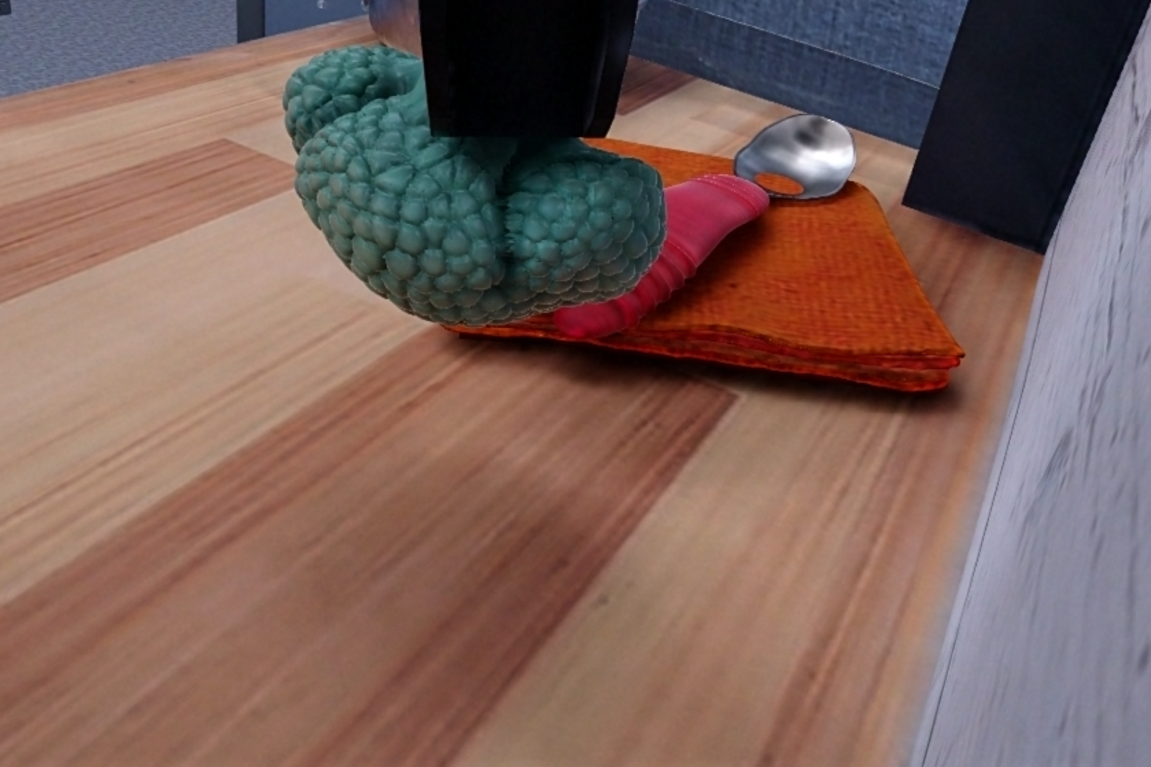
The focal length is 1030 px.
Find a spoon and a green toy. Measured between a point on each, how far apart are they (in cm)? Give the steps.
Spoon: at (815, 154), depth ~ 29.9 cm
Green toy: at (546, 251), depth ~ 13.2 cm
Offset in the image plane ~ 6.8 cm
Depth offset = 29.9 - 13.2 = 16.7 cm
Straight-line distance = sqrt(offset in the image plane**2 + depth offset**2) = sqrt(6.8**2 + 16.7**2) = 18.0 cm
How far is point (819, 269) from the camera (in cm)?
24.4
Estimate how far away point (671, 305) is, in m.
0.214
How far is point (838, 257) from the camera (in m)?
0.252
